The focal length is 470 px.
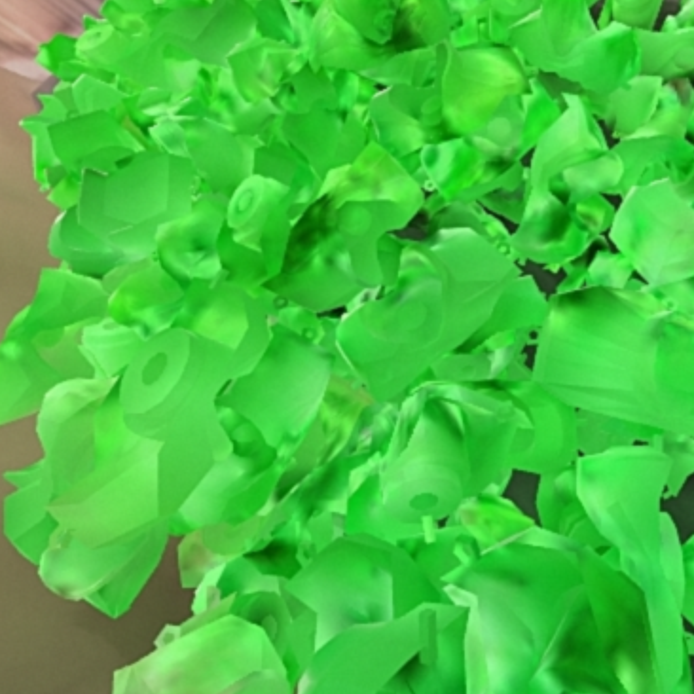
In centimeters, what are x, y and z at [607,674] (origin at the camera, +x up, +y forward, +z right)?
(-4.9, 7.5, 4.2)

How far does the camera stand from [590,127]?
13.1 cm

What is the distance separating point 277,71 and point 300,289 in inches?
3.88

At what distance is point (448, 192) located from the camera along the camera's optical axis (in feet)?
0.557

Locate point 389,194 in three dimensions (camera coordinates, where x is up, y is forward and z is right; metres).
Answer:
(0.048, 0.134, 0.014)

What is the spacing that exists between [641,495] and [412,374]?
0.204 feet

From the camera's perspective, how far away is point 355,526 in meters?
0.145

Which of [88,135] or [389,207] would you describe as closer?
[389,207]

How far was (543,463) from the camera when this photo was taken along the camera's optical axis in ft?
0.461

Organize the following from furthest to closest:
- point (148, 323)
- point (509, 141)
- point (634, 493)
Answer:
point (148, 323), point (509, 141), point (634, 493)

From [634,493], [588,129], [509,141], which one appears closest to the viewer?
[634,493]

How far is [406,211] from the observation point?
142mm

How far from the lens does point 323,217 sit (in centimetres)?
14.0

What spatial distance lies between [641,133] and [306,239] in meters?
0.167

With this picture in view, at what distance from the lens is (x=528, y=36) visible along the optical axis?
156 millimetres

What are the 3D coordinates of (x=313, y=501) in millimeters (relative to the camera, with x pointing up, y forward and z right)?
(-44, 162, -6)

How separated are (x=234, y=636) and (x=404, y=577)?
4.6 centimetres

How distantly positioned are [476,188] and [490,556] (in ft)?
0.451

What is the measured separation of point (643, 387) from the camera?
0.086 metres

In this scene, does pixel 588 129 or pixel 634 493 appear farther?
pixel 588 129

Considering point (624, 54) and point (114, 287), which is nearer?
point (624, 54)

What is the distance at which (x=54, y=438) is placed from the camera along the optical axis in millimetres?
175

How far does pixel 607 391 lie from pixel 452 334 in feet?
0.153
